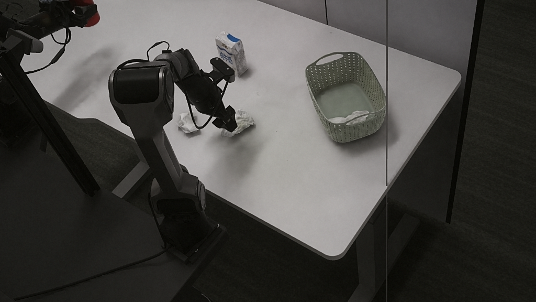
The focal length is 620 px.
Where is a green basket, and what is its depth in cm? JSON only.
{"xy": [345, 95], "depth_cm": 153.6}
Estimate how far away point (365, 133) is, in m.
1.432
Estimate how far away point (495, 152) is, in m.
2.266
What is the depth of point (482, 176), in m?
2.213
